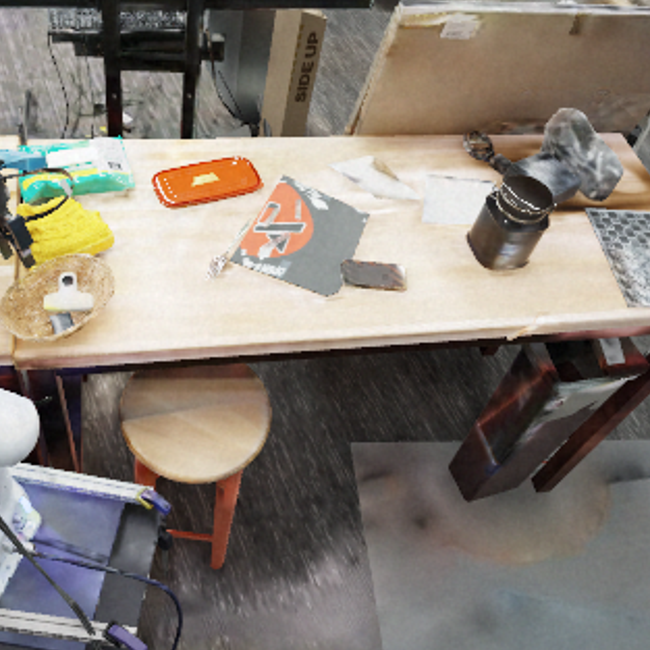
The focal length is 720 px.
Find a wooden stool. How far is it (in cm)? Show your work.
Location: (192, 445)
Edges: (120, 428), (242, 470)
Size in the image = √((242 − 120)² + (470 − 428)²) = 129 px
Physical size ≈ 27.9 cm
Distance from the camera = focal length × physical size / size in the image = 720 × 27.9 / 129 = 155.7 cm
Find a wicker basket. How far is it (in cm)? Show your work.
Location: (106, 287)
Edges: (8, 331), (107, 265)
Size in the image = √((107 − 8)² + (331 − 265)²) = 119 px
Physical size ≈ 22.0 cm
Distance from the camera = focal length × physical size / size in the image = 720 × 22.0 / 119 = 133.1 cm
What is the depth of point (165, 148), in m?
1.691
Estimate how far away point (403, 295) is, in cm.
149.4
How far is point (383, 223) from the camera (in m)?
1.620
